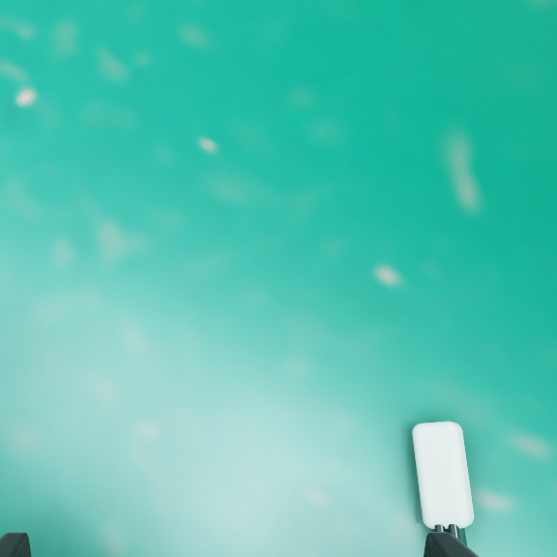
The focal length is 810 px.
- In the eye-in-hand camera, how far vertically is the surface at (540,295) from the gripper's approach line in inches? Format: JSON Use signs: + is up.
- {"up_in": 0.3}
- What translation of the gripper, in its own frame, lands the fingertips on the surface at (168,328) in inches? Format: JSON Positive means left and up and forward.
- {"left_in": 0.4, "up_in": 0.1, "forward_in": 2.5}
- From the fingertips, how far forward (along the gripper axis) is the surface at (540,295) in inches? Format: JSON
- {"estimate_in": 2.6}
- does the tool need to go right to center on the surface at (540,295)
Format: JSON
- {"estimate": true}
